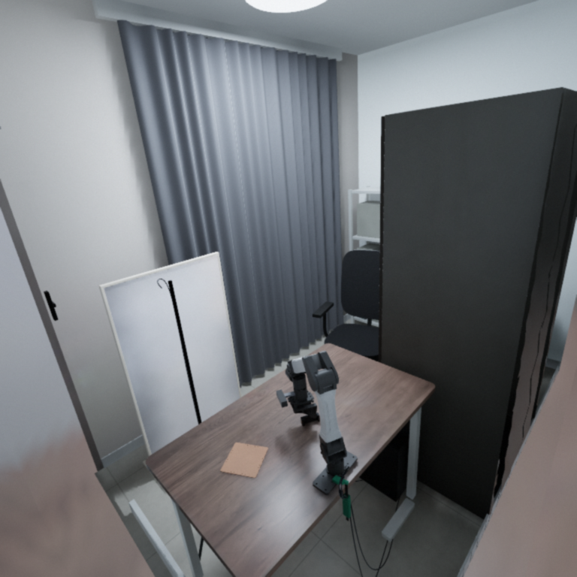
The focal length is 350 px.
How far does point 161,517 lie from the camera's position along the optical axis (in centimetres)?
200.6

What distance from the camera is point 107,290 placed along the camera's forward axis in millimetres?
1818

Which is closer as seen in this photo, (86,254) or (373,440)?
(373,440)

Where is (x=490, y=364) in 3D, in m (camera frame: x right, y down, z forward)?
(0.888, 0.336, 1.544)

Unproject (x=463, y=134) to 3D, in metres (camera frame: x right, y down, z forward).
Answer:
(0.669, -0.588, 1.344)

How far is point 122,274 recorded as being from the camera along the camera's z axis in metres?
2.21

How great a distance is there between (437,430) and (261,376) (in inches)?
67.48

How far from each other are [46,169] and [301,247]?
1962 mm

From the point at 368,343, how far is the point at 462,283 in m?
1.24

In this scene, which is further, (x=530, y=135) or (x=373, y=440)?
(x=373, y=440)

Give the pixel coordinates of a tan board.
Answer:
(236, 460)

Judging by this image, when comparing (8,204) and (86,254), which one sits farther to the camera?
(86,254)

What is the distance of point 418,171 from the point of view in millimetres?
1506

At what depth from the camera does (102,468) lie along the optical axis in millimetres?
2368

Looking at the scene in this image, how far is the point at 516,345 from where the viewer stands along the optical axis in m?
1.44

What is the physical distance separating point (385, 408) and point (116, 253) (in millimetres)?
1772

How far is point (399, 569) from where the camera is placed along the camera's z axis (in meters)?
1.66

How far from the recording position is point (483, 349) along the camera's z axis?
1545 mm
